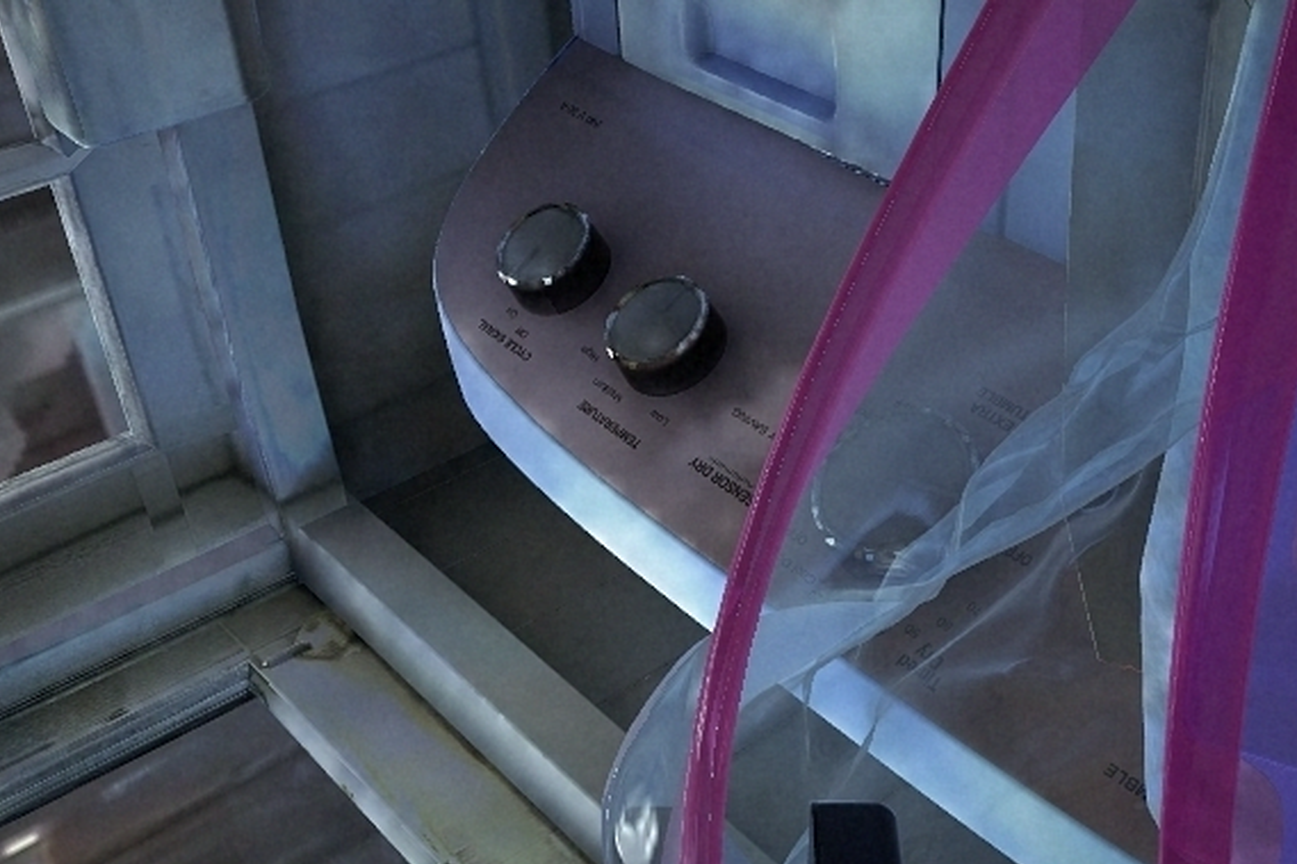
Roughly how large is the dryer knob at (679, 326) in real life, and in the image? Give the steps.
Actual size ≈ 5.0 cm
Endpoints: (617, 367), (713, 304)
Size in the image = √((713 - 617)² + (367 - 304)²) = 115 px
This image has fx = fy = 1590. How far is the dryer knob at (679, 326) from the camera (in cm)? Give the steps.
Depth = focal length · actual size / size in the image = 1590 · 5.0 / 115 = 69.1 cm
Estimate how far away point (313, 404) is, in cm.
98.8
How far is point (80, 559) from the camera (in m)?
0.961
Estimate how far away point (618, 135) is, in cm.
79.6
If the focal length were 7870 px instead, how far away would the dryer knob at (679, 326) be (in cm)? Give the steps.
Depth = focal length · actual size / size in the image = 7870 · 5.0 / 115 = 342.2 cm
